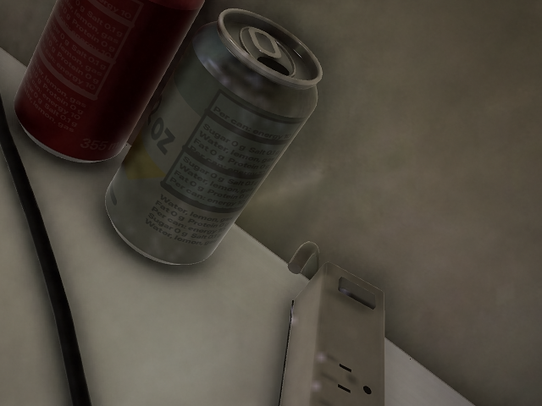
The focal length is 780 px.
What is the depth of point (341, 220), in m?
0.445
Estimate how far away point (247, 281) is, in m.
0.428
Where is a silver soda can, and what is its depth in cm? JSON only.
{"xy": [176, 175], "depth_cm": 36.5}
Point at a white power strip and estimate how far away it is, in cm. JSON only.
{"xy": [328, 351], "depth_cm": 36.0}
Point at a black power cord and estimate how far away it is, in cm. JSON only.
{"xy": [10, 152], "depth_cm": 39.6}
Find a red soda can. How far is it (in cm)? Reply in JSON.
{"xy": [94, 100], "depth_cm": 39.6}
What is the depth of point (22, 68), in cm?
46.9
